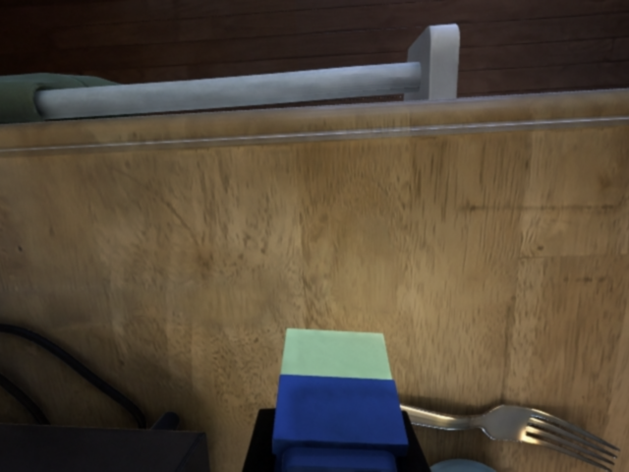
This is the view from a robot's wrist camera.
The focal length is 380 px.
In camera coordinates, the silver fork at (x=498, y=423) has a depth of 0.247 m.
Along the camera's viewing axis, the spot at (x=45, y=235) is 0.239 m out.
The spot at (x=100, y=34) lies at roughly 1.066 m from the camera.
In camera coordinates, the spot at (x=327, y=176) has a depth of 0.218 m.
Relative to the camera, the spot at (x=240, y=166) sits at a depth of 0.219 m.
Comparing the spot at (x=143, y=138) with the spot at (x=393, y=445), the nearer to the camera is the spot at (x=393, y=445).
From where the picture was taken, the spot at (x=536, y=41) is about 0.995 m away.
